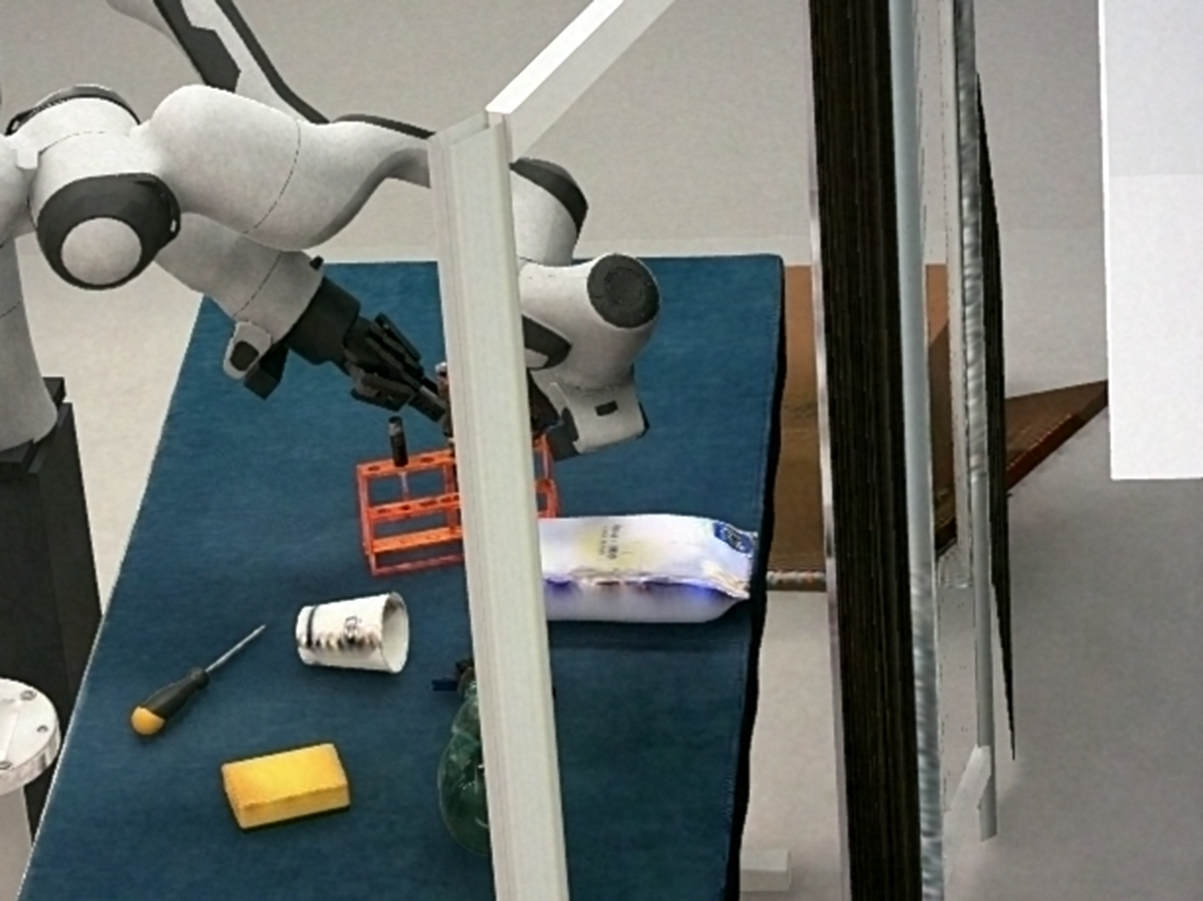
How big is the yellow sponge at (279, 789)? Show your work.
Physical size ~ 10.3 cm
Edge pixels: (230, 800), (345, 775)
Size in pixels = sqrt((345 - 230)**2 + (800 - 775)**2) = 118 px
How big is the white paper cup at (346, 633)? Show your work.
Physical size ~ 10.6 cm
Edge pixels: (296, 633), (408, 633)
Size in pixels = 408 - 296 = 112 px
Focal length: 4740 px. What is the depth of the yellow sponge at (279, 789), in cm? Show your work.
Depth = focal length * physical size / size in pixels = 4740 * 10.3 / 118 = 413.7 cm
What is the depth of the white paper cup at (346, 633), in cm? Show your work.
Depth = focal length * physical size / size in pixels = 4740 * 10.6 / 112 = 448.6 cm
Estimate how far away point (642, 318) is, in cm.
415.0
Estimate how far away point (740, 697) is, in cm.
422.3
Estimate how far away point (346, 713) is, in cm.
425.5
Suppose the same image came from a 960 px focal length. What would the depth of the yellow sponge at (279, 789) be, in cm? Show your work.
Depth = focal length * physical size / size in pixels = 960 * 10.3 / 118 = 83.8 cm
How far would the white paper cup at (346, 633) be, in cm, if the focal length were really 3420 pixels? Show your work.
Depth = focal length * physical size / size in pixels = 3420 * 10.6 / 112 = 323.7 cm
